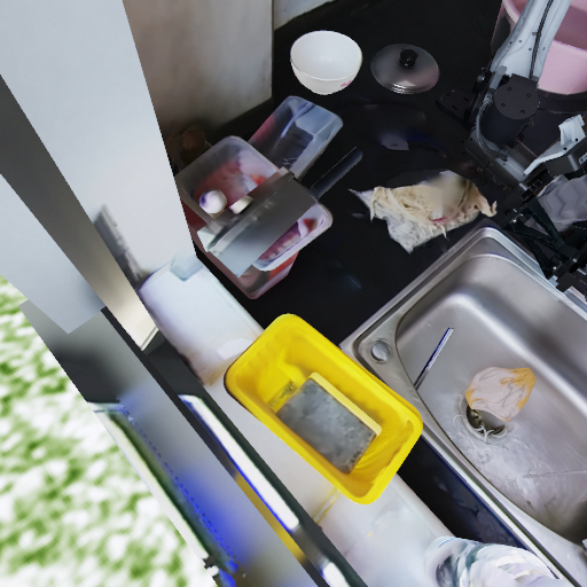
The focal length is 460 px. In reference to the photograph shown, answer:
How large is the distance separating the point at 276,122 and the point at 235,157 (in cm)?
25.4

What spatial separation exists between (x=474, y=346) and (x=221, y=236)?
2.120 feet

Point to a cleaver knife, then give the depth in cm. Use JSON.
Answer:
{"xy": [235, 257], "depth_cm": 62.4}

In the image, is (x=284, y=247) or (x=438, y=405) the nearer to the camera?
(x=284, y=247)

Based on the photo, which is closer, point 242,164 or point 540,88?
point 242,164

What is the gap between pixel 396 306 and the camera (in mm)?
813

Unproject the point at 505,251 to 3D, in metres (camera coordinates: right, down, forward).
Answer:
(0.409, -0.081, 0.881)

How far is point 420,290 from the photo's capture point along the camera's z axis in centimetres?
83.6

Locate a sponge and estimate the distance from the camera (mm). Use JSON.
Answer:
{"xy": [350, 438], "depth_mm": 547}

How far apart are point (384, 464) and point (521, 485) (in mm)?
528

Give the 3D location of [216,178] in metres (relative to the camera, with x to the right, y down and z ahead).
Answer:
(-0.124, -0.184, 0.728)

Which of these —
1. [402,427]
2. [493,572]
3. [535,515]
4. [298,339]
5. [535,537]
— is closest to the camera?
[493,572]

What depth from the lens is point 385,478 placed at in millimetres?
499

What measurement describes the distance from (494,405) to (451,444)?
25.6cm

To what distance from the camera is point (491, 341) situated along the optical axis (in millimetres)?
1000

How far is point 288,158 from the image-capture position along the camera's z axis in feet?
3.092

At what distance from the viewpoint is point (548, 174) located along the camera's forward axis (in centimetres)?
64.7

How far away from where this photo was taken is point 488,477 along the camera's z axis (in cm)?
88.0

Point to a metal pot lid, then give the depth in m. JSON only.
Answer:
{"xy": [398, 63], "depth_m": 1.056}

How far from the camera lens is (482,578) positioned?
374 mm
